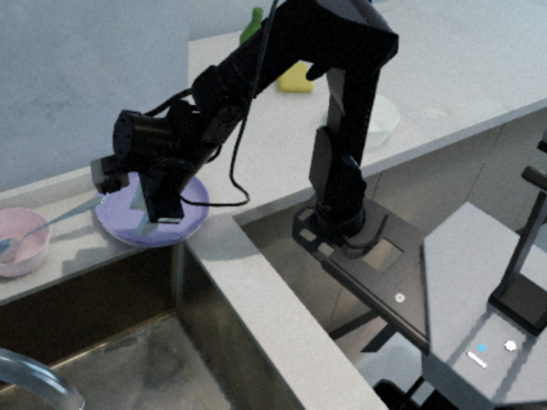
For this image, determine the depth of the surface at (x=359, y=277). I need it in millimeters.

Its depth is about 992 millimetres.

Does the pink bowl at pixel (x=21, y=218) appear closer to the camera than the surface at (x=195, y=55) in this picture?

yes

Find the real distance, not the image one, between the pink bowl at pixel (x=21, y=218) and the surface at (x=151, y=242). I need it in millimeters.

Just about 216 millimetres.

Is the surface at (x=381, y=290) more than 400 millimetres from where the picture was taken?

yes

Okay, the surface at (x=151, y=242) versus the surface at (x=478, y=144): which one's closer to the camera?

I'd say the surface at (x=151, y=242).

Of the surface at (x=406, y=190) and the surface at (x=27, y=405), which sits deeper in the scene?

The more distant is the surface at (x=406, y=190).

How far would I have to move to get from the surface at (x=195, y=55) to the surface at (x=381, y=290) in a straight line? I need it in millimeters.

approx 771 millimetres

